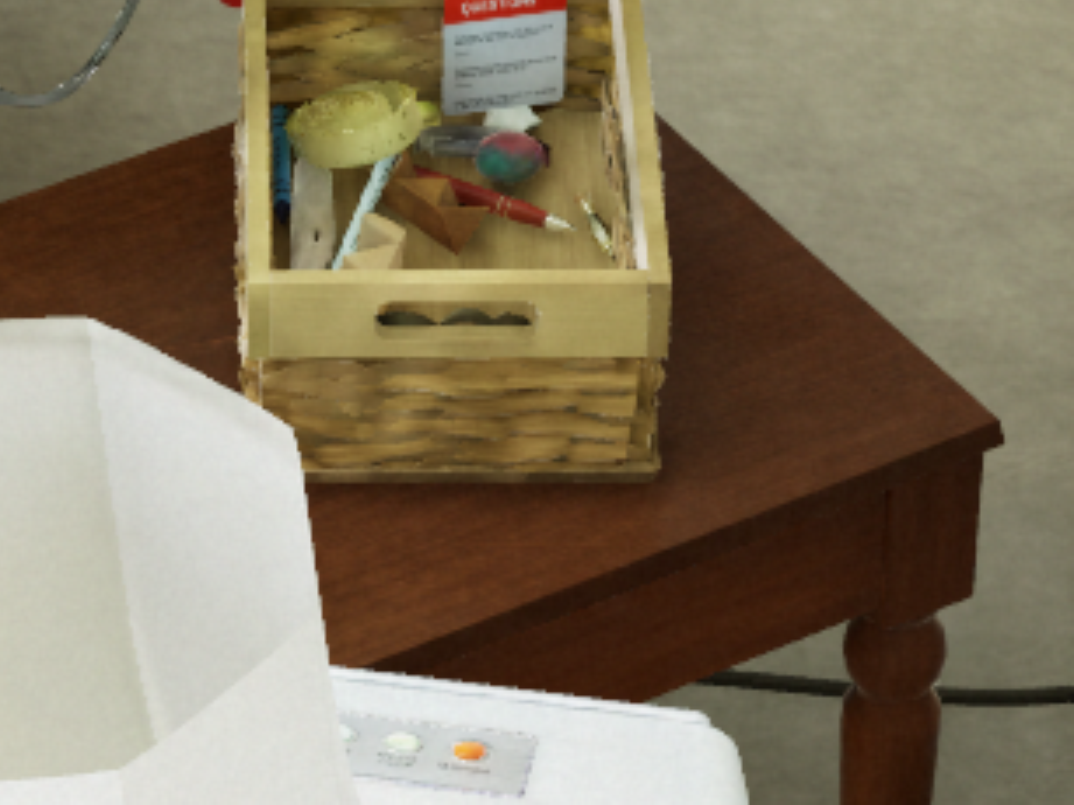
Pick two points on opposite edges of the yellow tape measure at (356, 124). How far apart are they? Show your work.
Actual size: about 6.4 cm
Endpoints: (294, 146), (416, 105)
Apparent size = sqrt((416 - 294)^2 + (146 - 105)^2) = 129 px
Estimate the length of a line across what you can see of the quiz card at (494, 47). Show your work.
Actual size: about 6.1 cm
Endpoints: (444, 47), (562, 47)
Apparent size = 562 - 444 = 118 px
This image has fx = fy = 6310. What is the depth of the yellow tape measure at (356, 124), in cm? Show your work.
Depth = focal length * actual size / apparent size = 6310 * 6.4 / 129 = 313.1 cm
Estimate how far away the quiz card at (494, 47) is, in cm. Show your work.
Depth = focal length * actual size / apparent size = 6310 * 6.1 / 118 = 326.2 cm
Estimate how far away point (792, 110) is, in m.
4.136
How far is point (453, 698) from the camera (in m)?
2.452
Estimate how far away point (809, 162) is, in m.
4.089
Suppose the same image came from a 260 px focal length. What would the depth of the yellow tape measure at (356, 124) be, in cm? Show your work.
Depth = focal length * actual size / apparent size = 260 * 6.4 / 129 = 12.9 cm
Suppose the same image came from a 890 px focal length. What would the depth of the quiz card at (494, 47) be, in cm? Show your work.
Depth = focal length * actual size / apparent size = 890 * 6.1 / 118 = 46.0 cm
